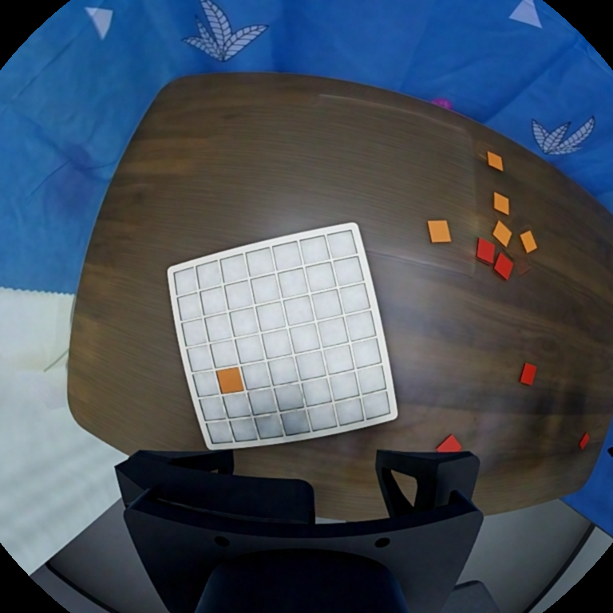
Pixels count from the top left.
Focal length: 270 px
Prompt: if the hand moves 300 millimetres straight ahead, does it still fall short of the orange square tile at <230, 380>
Return a boolean.
Response: false

Prompt: How far must you still advance to be level with the orange tile at <442, 235>?
Response: 111 millimetres

Prompt: Measure the sideways offset of the white grid board at <255, 294> from the jaws.
Response: left: 53 millimetres

Prompt: The orange tile at <442, 235> on the left side of the tool? Return a boolean.
Response: false

Prompt: Which way should I jog the tool to line it up with the orange square tile at <230, 380>, left or right?
Response: left

Prompt: In this picture, how far from the camera is the white grid board at <255, 294>?
Response: 274 millimetres

